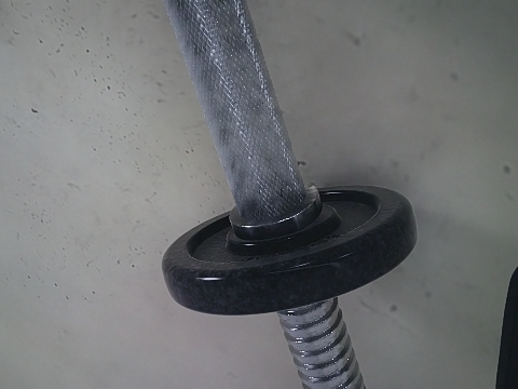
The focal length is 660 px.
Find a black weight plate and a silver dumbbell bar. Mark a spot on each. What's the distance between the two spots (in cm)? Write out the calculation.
Black weight plate: at (235, 282), depth ≈ 20.7 cm
Silver dumbbell bar: at (212, 29), depth ≈ 20.8 cm
Difference in the image plane ≈ 7.9 cm
Depth difference = 20.8 − 20.7 = 0.1 cm
Straight-line distance = √(difference in the image plane² + depth difference²) = √(7.9² + 0.1²) = 7.9 cm
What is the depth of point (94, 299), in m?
0.391
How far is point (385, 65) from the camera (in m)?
0.249
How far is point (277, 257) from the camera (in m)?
0.210
